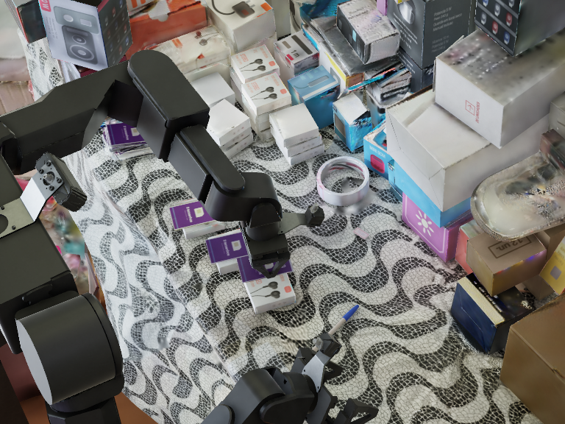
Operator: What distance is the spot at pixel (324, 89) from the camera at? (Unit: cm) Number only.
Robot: 230
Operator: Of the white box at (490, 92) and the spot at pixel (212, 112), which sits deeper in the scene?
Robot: spot at pixel (212, 112)
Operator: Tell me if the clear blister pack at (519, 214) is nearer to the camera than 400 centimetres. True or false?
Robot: true
